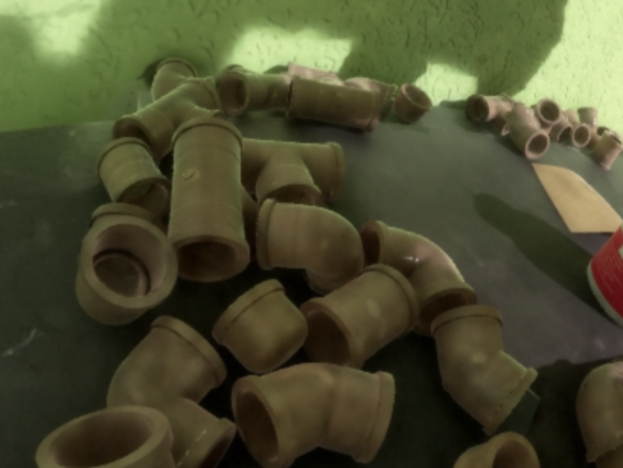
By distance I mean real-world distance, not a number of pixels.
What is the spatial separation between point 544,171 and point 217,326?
378 mm

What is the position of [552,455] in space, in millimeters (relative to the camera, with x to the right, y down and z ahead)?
(128, 109, 185)

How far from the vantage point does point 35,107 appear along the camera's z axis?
31.2 centimetres

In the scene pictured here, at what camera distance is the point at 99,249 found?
155mm

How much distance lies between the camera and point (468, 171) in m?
0.359

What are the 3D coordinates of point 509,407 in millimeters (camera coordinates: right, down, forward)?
(84, 70, 161)

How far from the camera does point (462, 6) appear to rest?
0.414 m

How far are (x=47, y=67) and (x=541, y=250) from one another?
414 millimetres

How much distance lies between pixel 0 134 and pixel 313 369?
0.260 meters

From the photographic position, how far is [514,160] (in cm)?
40.9

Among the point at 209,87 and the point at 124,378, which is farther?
the point at 209,87

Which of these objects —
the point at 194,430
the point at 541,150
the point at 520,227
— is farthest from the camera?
the point at 541,150

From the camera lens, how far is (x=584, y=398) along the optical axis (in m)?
0.193

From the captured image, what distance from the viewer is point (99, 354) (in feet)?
0.531

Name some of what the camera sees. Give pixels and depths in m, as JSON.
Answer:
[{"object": "pipe bend", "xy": [348, 410], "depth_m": 0.143}]

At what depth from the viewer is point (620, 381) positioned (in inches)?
7.38

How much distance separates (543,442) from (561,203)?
251 millimetres

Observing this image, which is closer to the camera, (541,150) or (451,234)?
(451,234)
